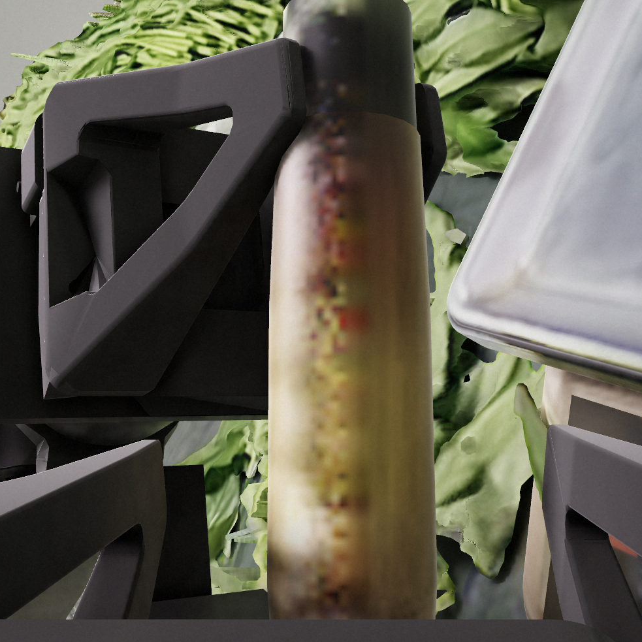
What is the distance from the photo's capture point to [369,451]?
13.0cm

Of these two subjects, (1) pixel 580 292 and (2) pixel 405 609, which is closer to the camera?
(2) pixel 405 609

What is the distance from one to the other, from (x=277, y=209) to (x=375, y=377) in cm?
3.2

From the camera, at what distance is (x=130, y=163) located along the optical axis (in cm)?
19.0

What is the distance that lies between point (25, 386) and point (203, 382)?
0.130 feet

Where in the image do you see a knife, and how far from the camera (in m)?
(354, 387), 0.132 m

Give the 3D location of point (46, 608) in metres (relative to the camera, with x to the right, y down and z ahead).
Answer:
(-0.108, 0.113, 0.366)

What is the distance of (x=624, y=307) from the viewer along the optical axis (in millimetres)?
263

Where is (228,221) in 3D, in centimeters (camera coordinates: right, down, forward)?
(-1.6, -1.7, 15.3)

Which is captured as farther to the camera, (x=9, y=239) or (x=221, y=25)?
(x=221, y=25)

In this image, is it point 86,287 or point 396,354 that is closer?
point 396,354

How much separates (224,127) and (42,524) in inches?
34.05

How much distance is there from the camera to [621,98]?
1.001 ft

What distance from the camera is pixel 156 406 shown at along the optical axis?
21.3 centimetres

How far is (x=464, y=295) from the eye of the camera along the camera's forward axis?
320 millimetres

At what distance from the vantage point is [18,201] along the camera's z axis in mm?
215

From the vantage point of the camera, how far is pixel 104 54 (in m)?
1.090
